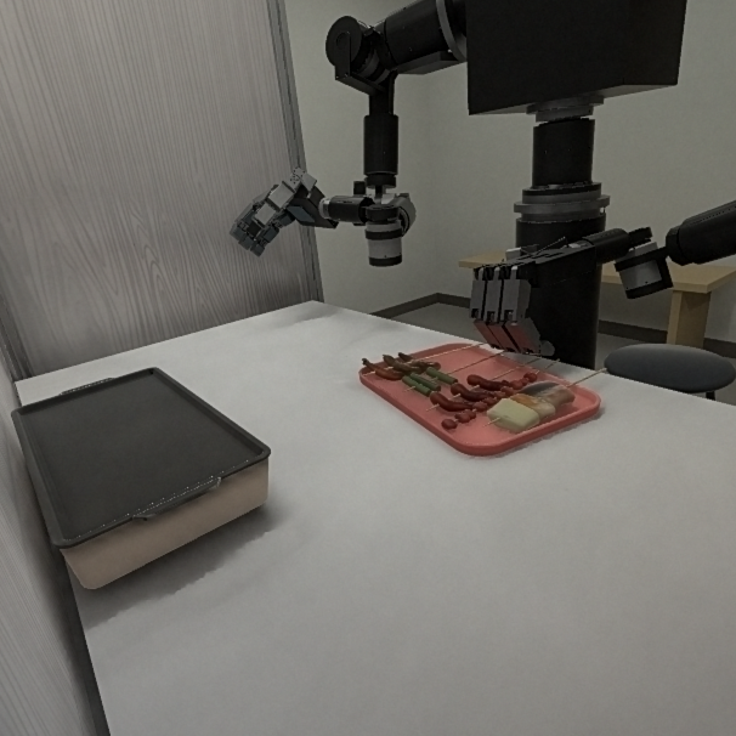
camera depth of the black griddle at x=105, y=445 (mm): 537
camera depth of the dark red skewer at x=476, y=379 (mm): 694
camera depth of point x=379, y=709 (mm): 307
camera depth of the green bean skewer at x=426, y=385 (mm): 713
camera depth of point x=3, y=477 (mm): 438
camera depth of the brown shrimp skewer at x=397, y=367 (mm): 774
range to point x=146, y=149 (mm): 1036
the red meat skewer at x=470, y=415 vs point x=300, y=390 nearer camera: red meat skewer at x=470, y=415
